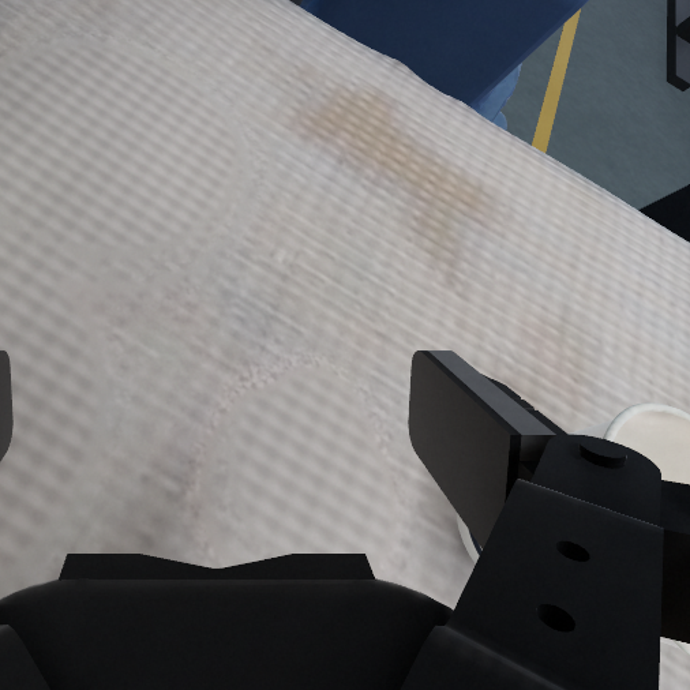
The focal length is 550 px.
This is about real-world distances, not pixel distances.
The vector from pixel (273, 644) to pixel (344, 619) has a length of 0.7 centimeters.
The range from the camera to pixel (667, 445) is 25.4 centimeters.
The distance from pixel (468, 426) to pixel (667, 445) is 17.7 centimeters.
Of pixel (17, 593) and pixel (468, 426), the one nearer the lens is pixel (17, 593).
